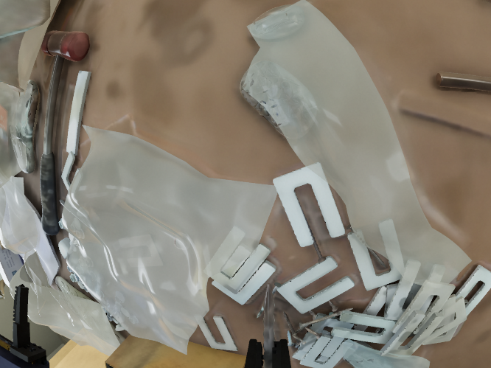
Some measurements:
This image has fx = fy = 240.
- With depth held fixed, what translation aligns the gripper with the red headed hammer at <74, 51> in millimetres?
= left: 184, then up: 190
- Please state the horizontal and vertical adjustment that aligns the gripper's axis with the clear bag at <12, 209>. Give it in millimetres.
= left: 367, then up: 21
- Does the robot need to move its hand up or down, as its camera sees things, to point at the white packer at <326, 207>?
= up
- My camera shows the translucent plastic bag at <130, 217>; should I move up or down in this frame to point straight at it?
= up
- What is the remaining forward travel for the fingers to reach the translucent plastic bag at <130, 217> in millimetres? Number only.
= 86
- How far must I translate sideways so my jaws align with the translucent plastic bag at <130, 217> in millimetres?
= left: 117
